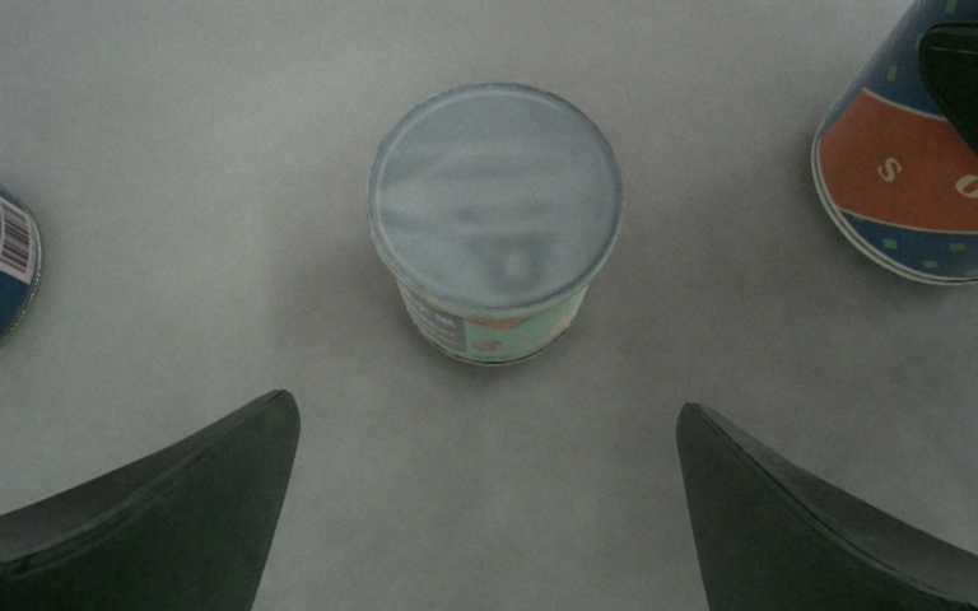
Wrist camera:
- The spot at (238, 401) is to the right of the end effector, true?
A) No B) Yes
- A
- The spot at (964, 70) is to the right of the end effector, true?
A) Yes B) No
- A
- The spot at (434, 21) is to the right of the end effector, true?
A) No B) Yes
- A
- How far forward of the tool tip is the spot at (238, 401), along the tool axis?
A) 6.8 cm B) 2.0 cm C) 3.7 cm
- C
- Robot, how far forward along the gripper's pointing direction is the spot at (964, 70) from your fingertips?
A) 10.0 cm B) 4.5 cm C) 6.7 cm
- C
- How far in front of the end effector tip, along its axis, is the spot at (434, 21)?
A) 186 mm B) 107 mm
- A
